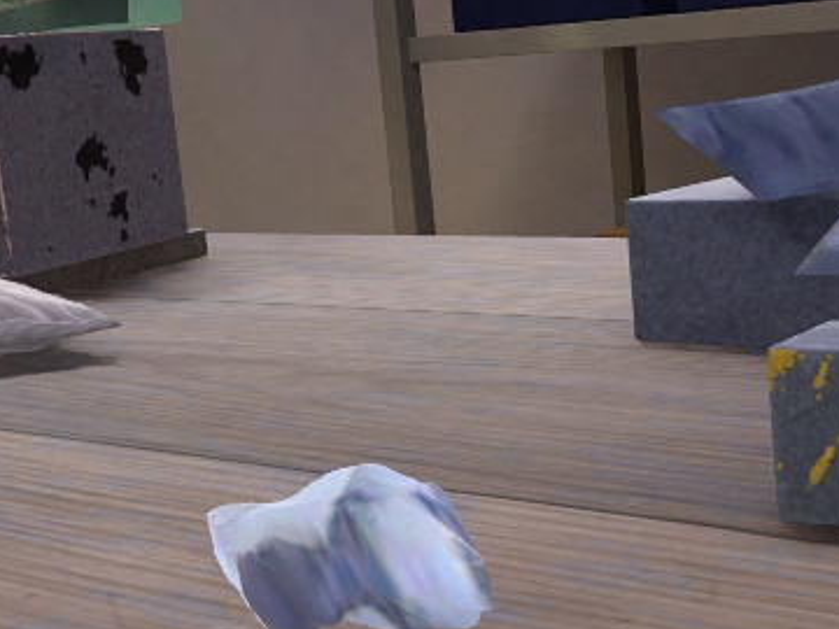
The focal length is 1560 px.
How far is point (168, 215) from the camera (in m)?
0.469
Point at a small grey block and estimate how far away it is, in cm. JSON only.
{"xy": [830, 413], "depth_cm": 18.1}
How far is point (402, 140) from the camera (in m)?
1.572
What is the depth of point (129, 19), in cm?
39.8
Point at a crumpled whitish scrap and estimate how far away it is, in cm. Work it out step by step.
Location: (311, 564)
Endpoints: (226, 573), (470, 538)
Size in the image = √((470 - 226)² + (573 - 538)²) = 246 px
Physical size ≈ 2.2 cm
Distance from the camera = focal length · physical size / size in the image = 1560 · 2.2 / 246 = 14.0 cm
